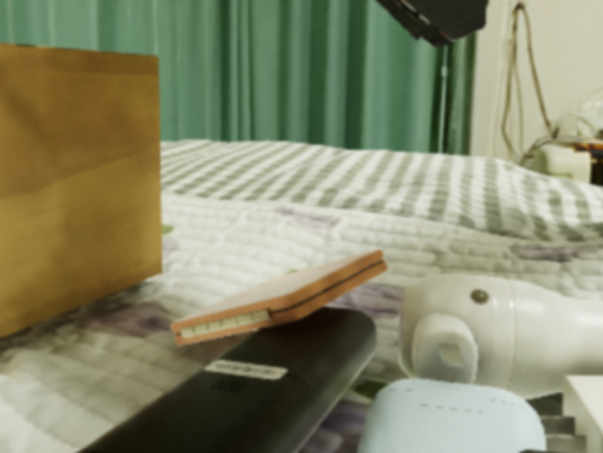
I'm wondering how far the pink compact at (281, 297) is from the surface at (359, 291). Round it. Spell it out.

eleven centimetres

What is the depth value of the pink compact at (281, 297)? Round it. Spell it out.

twenty-three centimetres

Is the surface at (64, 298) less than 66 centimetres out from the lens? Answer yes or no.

yes

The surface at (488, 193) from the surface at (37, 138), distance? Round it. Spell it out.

thirty-five centimetres

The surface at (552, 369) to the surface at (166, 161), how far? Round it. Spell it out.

forty-four centimetres

